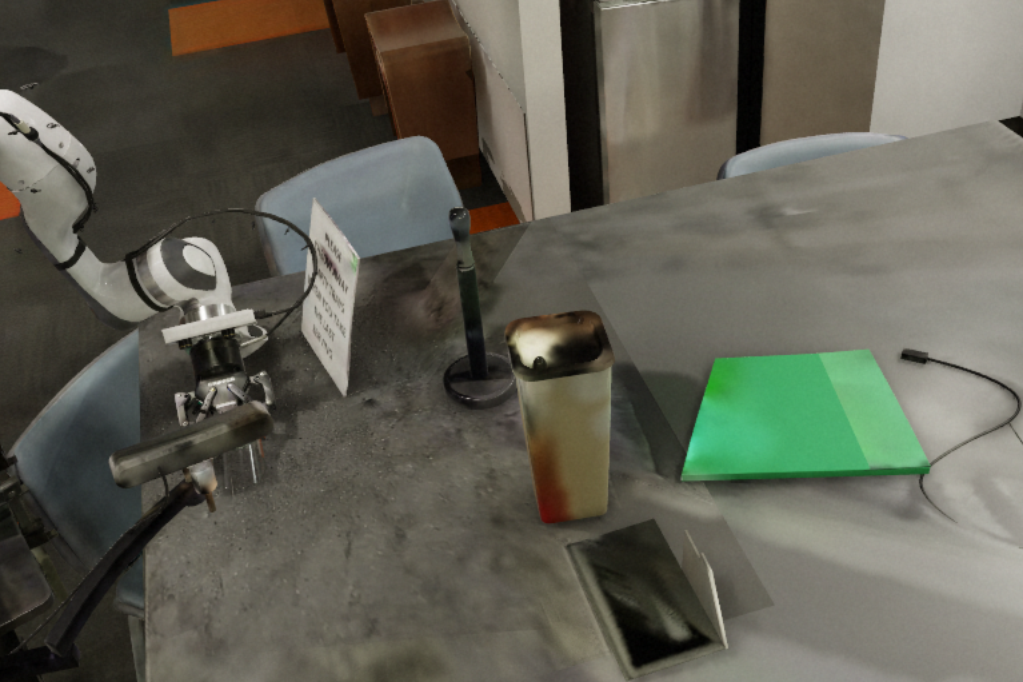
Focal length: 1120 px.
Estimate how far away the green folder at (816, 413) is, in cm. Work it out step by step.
Physical size: about 30.6 cm
Endpoints: (696, 417), (902, 411)
Apparent size = sqrt((902 - 696)^2 + (417 - 411)^2) = 206 px
Distance from the camera = focal length * physical size / apparent size = 1120 * 30.6 / 206 = 166.4 cm
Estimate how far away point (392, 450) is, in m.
1.707
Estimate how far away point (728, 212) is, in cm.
217.0
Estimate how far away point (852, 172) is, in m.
2.258
